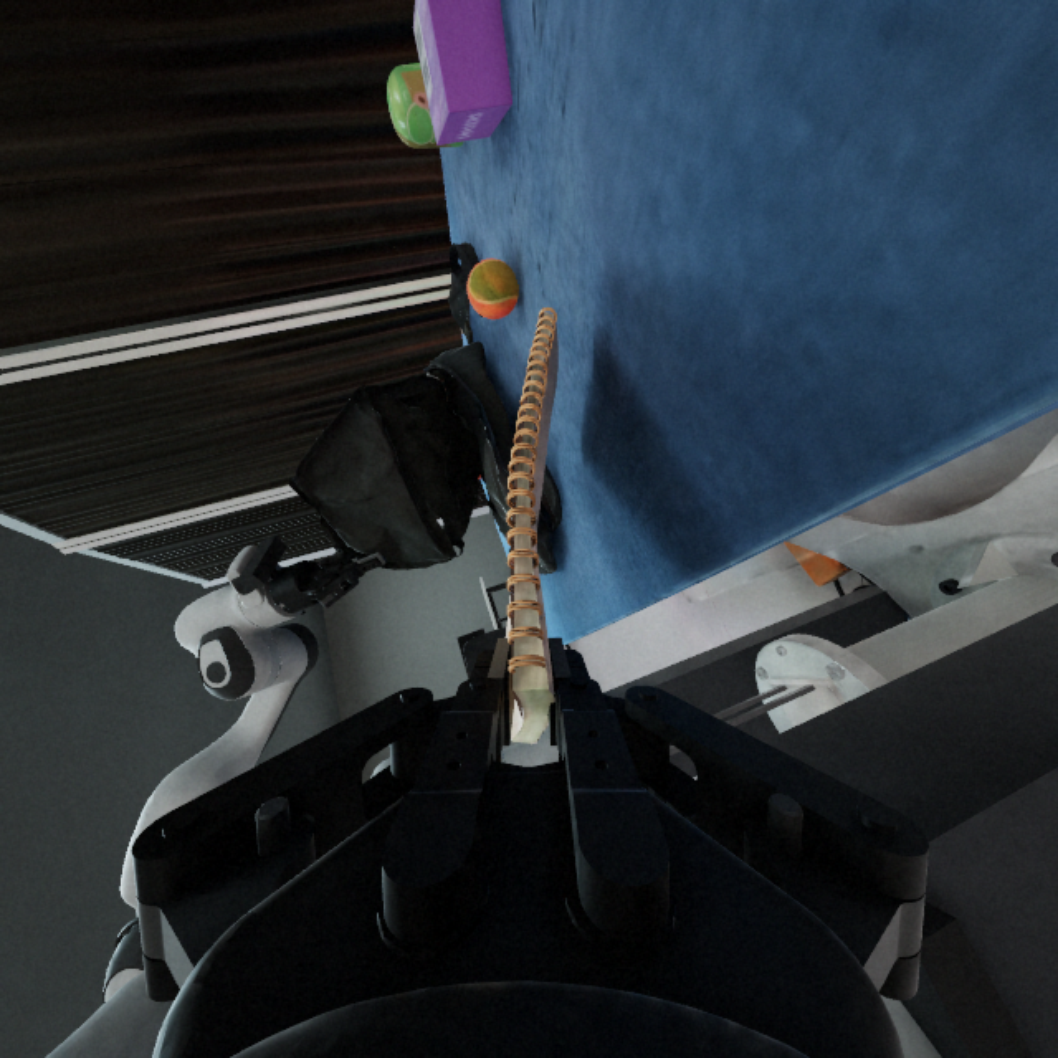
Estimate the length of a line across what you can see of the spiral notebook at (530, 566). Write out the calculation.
Physical span ≈ 19.1 cm
Edges: (529, 743), (533, 340)
Span in pixels = sqrt((533 - 529)^2 + (743 - 340)^2) = 403 px
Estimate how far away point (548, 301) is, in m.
0.29
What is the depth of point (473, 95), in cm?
24.4
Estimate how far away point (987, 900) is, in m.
0.14
